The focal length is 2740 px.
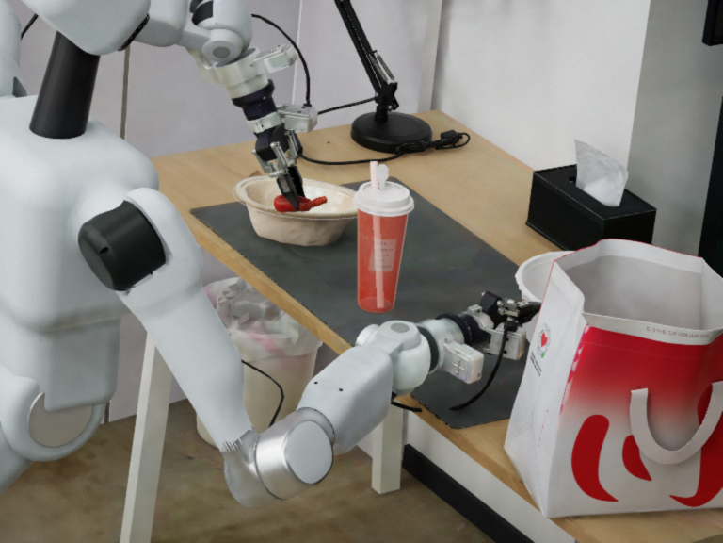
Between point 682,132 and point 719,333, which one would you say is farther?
point 682,132

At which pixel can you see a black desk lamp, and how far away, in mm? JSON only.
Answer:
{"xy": [382, 138], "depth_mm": 4763}

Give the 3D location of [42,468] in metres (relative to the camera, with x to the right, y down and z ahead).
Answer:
(-0.599, 0.369, 5.147)

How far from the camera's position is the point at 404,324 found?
3.82 meters

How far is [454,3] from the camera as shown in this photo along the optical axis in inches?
192.59

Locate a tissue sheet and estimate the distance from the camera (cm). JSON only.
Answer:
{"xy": [602, 184], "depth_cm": 443.4}

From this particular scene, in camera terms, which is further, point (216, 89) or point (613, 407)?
point (216, 89)

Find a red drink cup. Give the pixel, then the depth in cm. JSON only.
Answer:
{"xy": [374, 240], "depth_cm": 412.5}

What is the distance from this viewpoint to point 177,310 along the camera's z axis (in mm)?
3442

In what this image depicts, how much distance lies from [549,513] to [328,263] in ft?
2.65

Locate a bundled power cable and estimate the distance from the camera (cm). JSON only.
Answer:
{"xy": [446, 139], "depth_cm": 479.2}

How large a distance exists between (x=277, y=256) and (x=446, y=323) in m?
0.54

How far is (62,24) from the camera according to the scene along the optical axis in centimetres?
345.7

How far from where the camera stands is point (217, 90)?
5.17 metres

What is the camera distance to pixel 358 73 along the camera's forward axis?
509.7cm

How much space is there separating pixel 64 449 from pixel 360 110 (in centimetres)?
158.0

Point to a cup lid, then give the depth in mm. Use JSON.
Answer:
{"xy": [382, 201], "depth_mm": 4094}

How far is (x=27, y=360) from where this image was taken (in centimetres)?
360.0

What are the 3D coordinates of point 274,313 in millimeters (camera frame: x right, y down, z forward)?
(-163, 78, 5126)

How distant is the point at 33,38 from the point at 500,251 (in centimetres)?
100.9

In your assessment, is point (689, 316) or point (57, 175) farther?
point (689, 316)

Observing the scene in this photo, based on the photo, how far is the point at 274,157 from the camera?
4155mm
